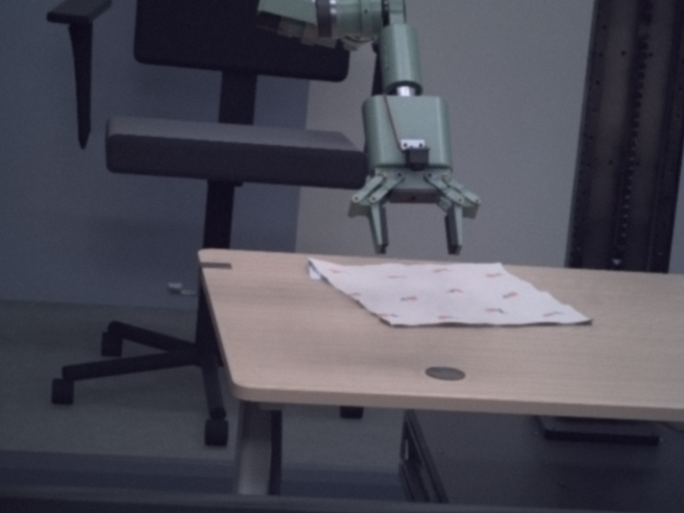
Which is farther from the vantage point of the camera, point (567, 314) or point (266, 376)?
point (567, 314)

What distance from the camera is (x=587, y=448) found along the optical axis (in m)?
3.890

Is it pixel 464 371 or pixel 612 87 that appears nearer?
pixel 464 371

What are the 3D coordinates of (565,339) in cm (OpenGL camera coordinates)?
(27.3, -10.1, -328.7)

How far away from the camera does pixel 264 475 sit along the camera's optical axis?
3.217 meters

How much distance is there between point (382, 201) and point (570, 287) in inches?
21.00

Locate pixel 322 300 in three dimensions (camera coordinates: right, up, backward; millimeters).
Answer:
(-24, -55, -3359)

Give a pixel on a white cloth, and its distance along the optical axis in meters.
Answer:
(448,288), 3.451 meters

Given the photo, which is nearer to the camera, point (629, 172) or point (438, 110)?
point (438, 110)

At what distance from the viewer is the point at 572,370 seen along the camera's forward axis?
3.160m

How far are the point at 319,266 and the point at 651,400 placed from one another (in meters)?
0.583

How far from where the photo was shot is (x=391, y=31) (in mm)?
3159

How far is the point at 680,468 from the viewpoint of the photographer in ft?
12.601

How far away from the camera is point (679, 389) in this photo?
3.125 metres

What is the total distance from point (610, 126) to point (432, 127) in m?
0.833

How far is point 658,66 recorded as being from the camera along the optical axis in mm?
3861

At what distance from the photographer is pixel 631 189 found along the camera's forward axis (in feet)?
12.811

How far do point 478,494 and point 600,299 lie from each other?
1.151ft
